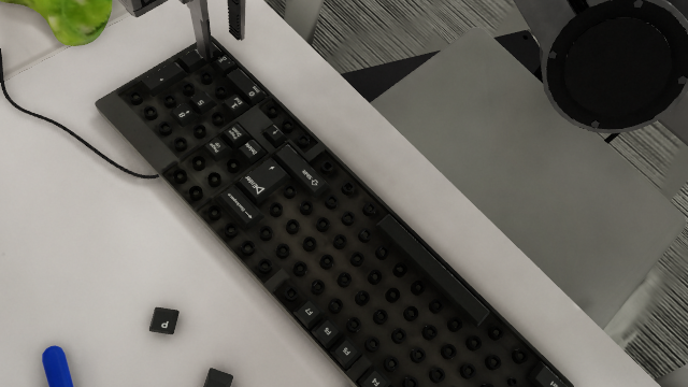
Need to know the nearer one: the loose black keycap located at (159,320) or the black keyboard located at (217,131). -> the loose black keycap
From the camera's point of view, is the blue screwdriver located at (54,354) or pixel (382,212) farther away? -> pixel (382,212)
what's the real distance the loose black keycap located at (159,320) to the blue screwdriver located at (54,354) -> about 72 mm
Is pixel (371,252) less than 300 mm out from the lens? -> no
